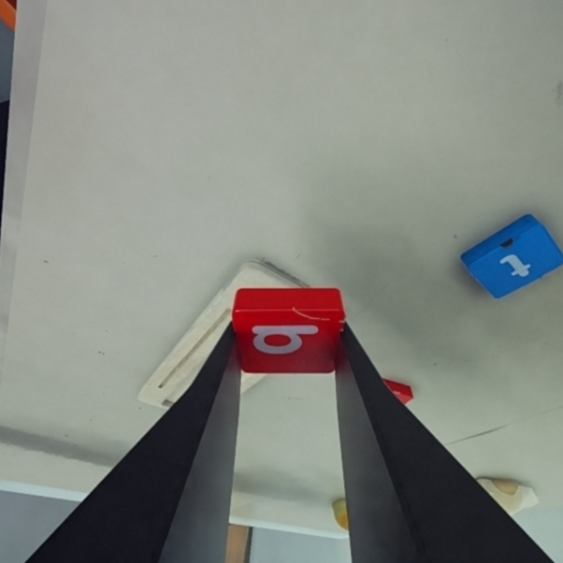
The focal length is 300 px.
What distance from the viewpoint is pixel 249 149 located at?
0.367 feet

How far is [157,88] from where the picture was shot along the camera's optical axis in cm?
10.0

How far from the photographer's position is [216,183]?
0.121 metres

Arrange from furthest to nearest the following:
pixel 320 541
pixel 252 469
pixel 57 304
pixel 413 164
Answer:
1. pixel 320 541
2. pixel 252 469
3. pixel 57 304
4. pixel 413 164

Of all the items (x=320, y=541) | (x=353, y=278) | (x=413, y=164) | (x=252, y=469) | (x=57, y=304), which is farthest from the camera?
(x=320, y=541)

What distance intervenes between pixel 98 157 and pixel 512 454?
0.450m

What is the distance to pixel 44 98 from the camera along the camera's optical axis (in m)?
0.104

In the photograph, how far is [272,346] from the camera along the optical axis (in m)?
0.090

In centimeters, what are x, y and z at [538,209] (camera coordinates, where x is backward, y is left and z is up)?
(-12.4, -10.9, 3.0)

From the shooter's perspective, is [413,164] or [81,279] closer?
[413,164]

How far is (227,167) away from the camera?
0.117 metres

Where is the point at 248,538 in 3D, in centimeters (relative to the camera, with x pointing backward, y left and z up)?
(-108.6, 12.2, -95.9)

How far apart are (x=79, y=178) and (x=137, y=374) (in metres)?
0.155

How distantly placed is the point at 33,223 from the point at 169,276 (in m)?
0.062

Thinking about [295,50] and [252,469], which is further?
[252,469]

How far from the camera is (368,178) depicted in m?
0.117

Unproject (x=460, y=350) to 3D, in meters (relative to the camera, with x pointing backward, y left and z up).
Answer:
(-0.191, -0.118, -0.045)

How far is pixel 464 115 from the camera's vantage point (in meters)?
0.102

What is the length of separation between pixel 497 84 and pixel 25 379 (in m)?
0.335

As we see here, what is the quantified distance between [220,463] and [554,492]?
59.3 centimetres

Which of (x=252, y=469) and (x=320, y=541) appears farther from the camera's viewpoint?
(x=320, y=541)

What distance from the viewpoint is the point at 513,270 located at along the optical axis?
5.26 inches

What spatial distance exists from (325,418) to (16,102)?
281mm
